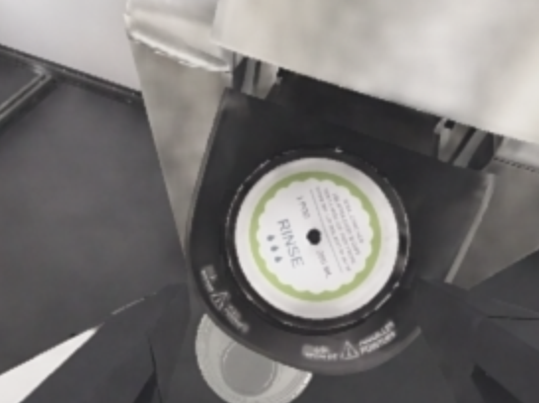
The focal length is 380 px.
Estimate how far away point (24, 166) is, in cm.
47.7
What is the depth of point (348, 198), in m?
0.121
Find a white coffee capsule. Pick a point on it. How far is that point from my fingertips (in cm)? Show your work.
Where the fingertips would meet: pixel (304, 325), depth ≈ 9.5 cm
White coffee capsule: pixel (291, 265), depth ≈ 12.0 cm
Ahead = object depth - fingertip depth = 12.0 - 9.5 = 2.5 cm
Right of the fingertips ≈ 0.0 cm
Down from the fingertips ≈ -1.1 cm
Distance = √(ahead² + right² + down²) = √(2.5² + 0.0² + (-1.1)²) = 2.7 cm
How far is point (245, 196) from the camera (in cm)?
12.6
